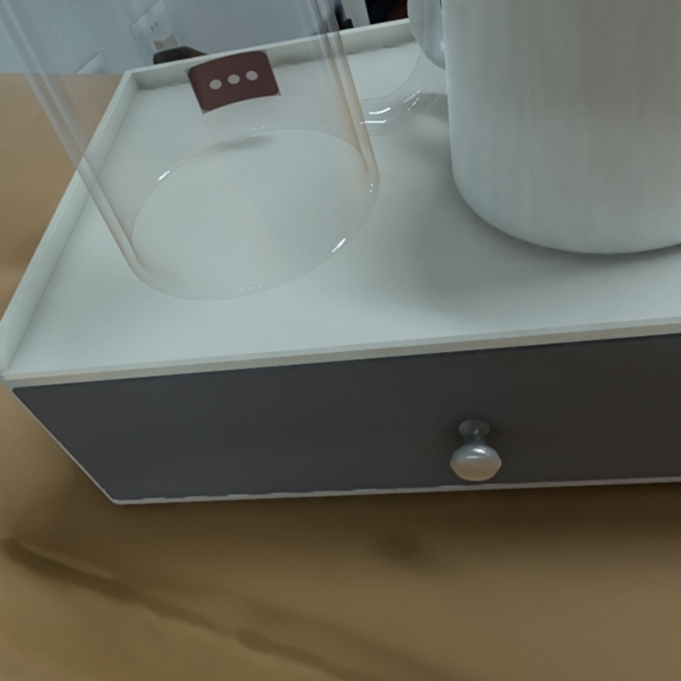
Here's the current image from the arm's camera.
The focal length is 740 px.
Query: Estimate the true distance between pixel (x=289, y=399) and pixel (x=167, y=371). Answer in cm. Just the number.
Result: 3.1
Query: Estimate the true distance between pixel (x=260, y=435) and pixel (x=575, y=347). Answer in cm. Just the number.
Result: 8.6
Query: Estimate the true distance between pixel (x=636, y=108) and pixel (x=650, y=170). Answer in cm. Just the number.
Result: 1.5
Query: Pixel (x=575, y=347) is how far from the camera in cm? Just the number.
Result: 16.3
